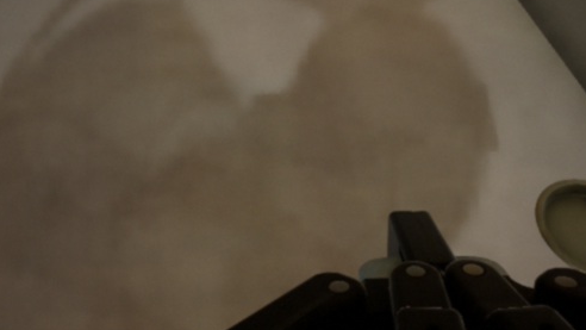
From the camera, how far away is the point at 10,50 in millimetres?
340

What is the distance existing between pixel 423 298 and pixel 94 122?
0.246 meters

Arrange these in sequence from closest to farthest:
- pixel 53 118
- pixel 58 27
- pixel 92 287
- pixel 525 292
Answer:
pixel 525 292 → pixel 92 287 → pixel 53 118 → pixel 58 27

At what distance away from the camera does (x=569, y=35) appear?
14.79 inches

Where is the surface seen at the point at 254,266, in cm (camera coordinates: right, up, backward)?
(-1.8, -4.8, -26.1)

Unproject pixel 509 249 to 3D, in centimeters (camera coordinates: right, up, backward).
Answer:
(10.8, -4.2, -27.5)

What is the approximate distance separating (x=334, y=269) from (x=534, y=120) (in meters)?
0.163

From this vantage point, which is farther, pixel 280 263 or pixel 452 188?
pixel 452 188

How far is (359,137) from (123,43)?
0.163 metres

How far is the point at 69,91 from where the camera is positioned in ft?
1.058

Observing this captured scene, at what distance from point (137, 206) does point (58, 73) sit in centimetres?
11.2

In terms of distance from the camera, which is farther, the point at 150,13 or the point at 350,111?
the point at 150,13

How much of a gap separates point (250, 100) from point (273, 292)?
12.3 cm

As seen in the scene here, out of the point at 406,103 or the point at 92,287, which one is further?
the point at 406,103

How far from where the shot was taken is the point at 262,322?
0.350ft

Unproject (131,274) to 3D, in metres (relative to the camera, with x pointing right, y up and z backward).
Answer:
(-0.074, -0.051, -0.254)

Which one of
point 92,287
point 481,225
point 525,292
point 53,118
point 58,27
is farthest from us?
point 58,27

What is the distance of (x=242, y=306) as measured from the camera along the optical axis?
0.248m

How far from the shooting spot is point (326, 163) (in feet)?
0.988

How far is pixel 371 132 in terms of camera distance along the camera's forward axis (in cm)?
31.7

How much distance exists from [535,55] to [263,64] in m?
0.183

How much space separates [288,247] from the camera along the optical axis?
26.8 centimetres

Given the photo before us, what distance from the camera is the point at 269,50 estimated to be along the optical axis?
1.165ft
